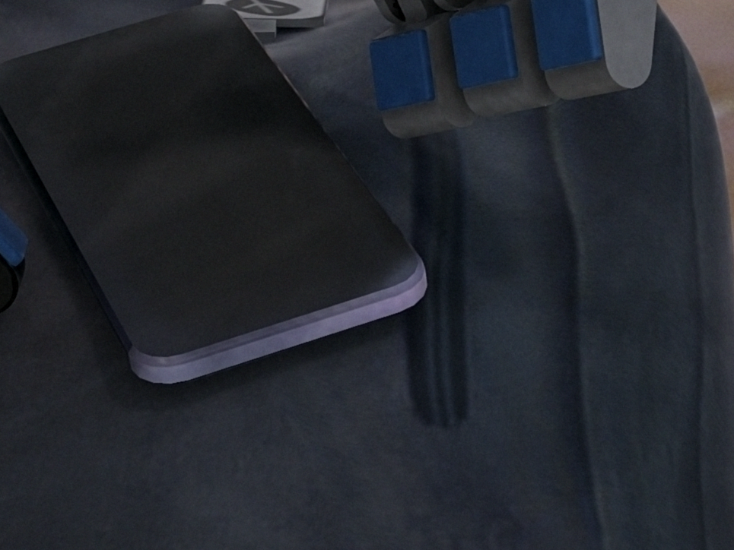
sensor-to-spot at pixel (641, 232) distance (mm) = 767
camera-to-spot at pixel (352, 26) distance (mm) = 846
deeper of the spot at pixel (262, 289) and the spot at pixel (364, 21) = spot at pixel (364, 21)
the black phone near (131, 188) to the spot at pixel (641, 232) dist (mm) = 141
